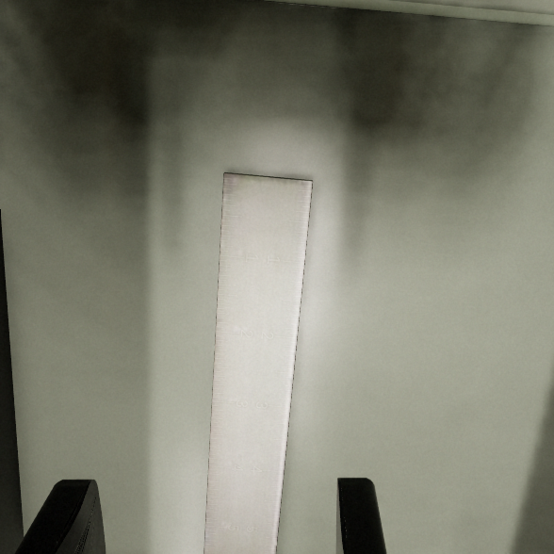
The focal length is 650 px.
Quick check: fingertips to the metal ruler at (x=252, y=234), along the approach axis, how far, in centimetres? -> 7.9 centimeters
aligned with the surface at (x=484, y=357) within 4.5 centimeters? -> no
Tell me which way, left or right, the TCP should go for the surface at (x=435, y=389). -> right
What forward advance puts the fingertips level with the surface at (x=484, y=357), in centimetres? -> 8.3 centimeters
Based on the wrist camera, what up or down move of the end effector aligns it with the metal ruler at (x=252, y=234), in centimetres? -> 3.5 centimeters up
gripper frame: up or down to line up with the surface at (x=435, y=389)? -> down
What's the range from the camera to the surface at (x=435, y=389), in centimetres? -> 21.4 centimeters
